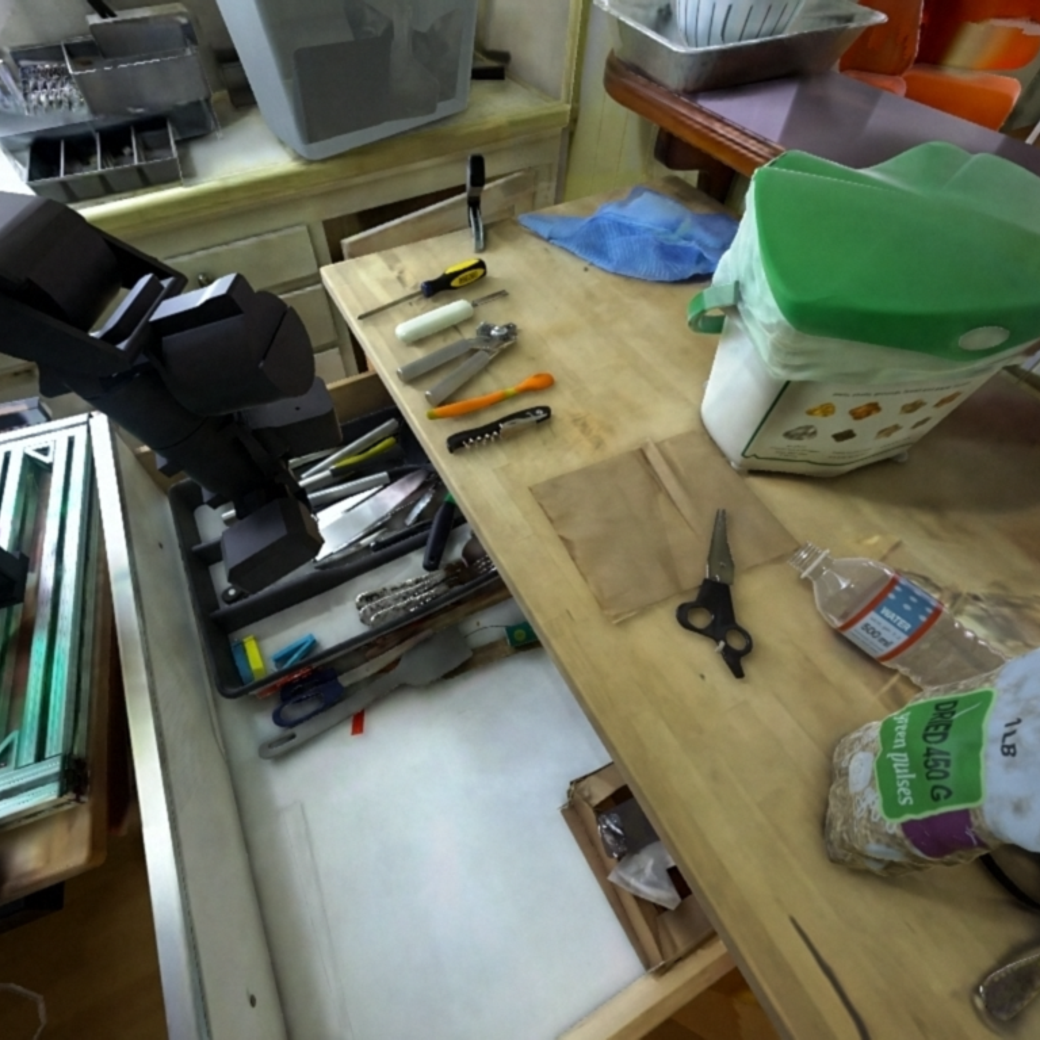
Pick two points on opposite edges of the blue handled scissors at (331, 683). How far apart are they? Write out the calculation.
True size ≈ 20.0 cm
Edges: (272, 713), (433, 633)
Size in pixels = √((433 - 272)² + (713 - 633)²) = 180 px
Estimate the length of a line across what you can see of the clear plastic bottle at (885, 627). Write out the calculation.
True size ≈ 6.3 cm
Edges: (867, 652), (917, 586)
Size in pixels = √((917 - 867)² + (652 - 586)²) = 83 px
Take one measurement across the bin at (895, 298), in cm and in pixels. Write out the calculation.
True size ≈ 27.1 cm
Edges: (779, 155), (958, 404)
Size in pixels = √((958 - 779)² + (404 - 155)²) = 307 px
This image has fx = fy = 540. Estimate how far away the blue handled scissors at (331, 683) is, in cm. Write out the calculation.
Distance from the camera = focal length × true size / size in pixels = 540 × 20.0 / 180 = 60.0 cm
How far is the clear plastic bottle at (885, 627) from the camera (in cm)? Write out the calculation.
Distance from the camera = focal length × true size / size in pixels = 540 × 6.3 / 83 = 41.0 cm
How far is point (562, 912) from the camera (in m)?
0.513
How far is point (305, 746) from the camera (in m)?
0.602
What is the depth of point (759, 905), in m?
0.357
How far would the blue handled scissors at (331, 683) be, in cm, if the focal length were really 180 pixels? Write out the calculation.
Distance from the camera = focal length × true size / size in pixels = 180 × 20.0 / 180 = 20.0 cm
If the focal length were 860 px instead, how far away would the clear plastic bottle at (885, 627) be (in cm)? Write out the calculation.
Distance from the camera = focal length × true size / size in pixels = 860 × 6.3 / 83 = 65.3 cm
